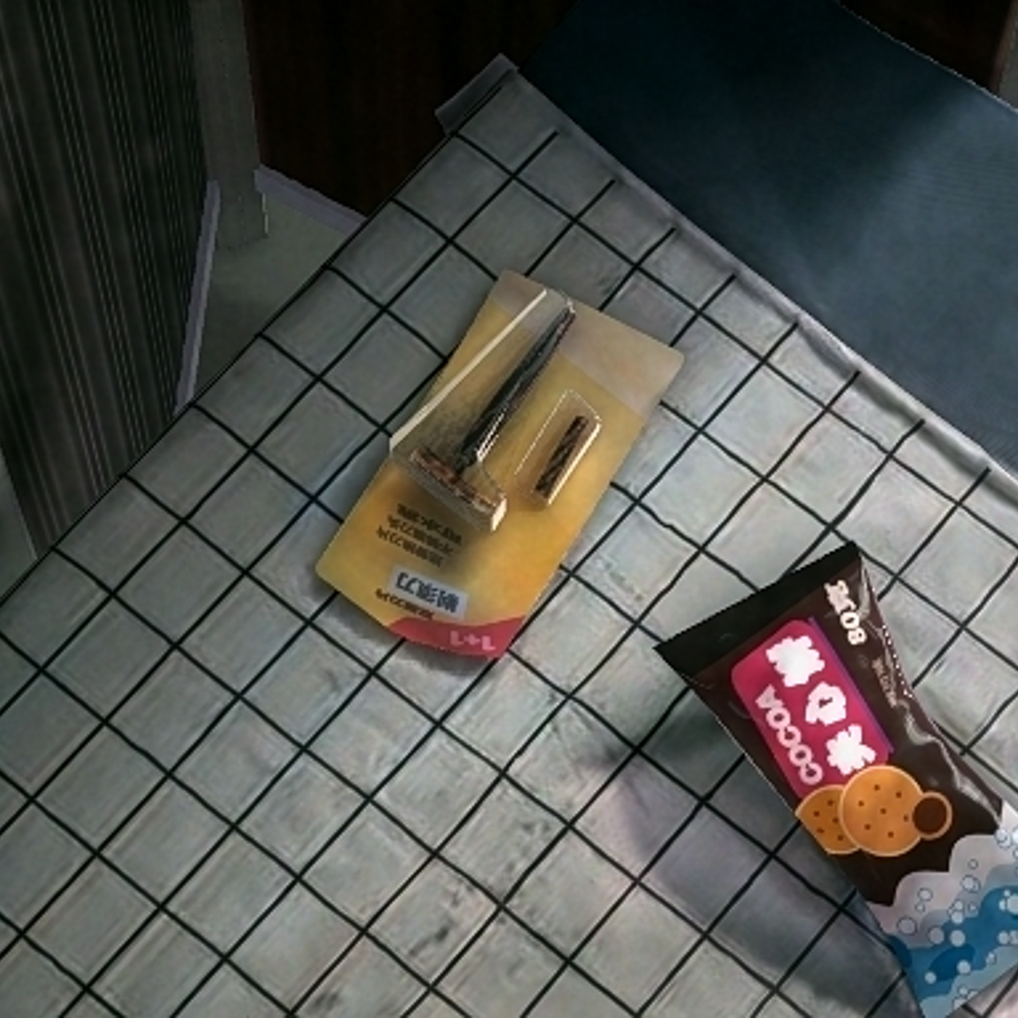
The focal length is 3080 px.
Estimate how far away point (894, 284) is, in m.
1.48
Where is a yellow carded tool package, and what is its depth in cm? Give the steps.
Pixel: (499, 505)
Opposite edges: (414, 415), (585, 522)
Size in the image = sqrt((585 - 414)^2 + (522 - 415)^2) = 202 px
Real size: about 9.3 cm
Depth = focal length * real size / size in the image = 3080 * 9.3 / 202 = 141.8 cm
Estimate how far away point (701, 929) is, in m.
1.34
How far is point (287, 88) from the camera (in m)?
2.12
